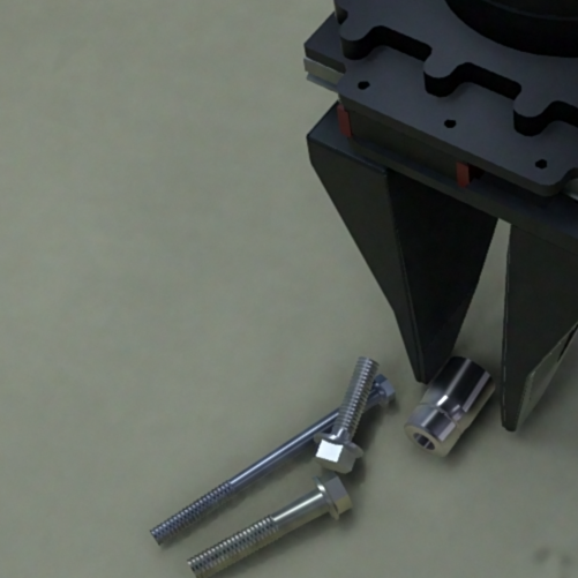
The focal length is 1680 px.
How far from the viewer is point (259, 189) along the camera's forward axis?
44.3 centimetres

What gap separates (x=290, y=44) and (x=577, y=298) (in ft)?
0.561

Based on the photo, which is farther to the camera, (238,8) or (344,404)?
(238,8)

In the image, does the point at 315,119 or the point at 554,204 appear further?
the point at 315,119

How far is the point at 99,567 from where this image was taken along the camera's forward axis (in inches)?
15.11

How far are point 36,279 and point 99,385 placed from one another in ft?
0.128

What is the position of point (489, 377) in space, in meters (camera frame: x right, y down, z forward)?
(0.046, 0.021, 0.388)

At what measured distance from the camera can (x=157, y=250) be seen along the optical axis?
1.429 feet

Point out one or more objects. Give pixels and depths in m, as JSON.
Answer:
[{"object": "long thin metal rod", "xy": [325, 425], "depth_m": 0.391}, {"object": "thick silver bolt", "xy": [254, 537], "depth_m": 0.375}, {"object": "silver socket", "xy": [457, 410], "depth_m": 0.383}, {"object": "short silver bolt", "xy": [342, 457], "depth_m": 0.382}]

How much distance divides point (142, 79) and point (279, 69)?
3.9cm

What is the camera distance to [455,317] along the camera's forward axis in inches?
15.49

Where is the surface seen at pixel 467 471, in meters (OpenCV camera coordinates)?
(0.041, 0.042, 0.386)

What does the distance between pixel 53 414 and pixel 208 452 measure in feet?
0.134

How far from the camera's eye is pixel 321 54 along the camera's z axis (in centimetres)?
33.4

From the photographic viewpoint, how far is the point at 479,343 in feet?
1.334

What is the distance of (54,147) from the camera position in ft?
1.513

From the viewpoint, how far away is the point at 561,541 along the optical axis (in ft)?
1.224

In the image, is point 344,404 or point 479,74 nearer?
point 479,74
